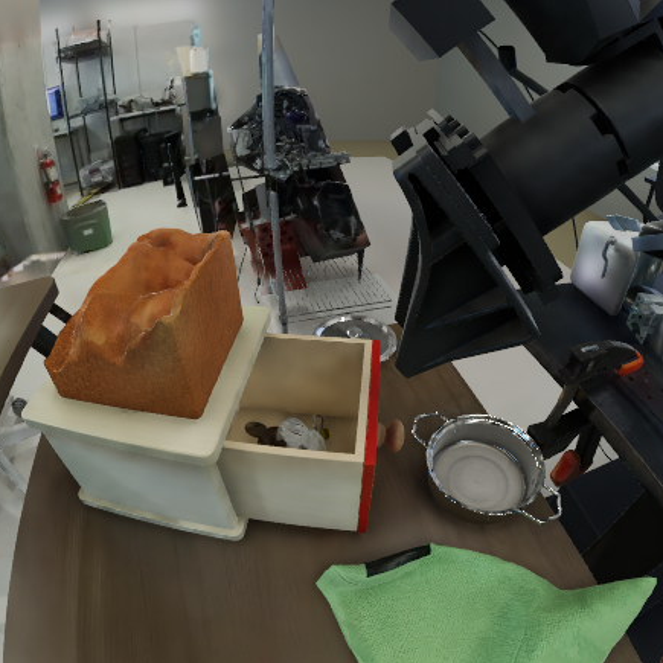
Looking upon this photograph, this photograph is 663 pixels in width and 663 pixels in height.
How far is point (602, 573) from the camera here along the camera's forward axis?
0.351 metres

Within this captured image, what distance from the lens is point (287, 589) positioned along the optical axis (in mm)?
242

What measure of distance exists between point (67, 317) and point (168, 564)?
0.280 metres

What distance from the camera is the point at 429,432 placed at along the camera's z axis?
0.358 m

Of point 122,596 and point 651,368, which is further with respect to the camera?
point 651,368

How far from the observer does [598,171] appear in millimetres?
141

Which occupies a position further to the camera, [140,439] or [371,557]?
[371,557]

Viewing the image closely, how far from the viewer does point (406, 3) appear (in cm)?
10.4

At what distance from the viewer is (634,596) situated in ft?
0.589

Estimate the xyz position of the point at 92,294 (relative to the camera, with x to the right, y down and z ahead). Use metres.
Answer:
(-0.134, -0.021, 0.204)

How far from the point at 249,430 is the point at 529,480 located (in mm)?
233

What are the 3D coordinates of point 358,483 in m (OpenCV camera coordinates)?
(0.016, 0.090, 0.232)

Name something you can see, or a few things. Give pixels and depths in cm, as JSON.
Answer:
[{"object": "steel pot", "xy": [473, 468], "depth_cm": 32.2}]

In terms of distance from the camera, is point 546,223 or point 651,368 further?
point 651,368

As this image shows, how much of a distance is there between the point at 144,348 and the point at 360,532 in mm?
193

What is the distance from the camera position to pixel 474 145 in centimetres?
13.8

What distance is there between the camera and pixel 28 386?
1394 mm

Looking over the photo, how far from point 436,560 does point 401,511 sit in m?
0.051
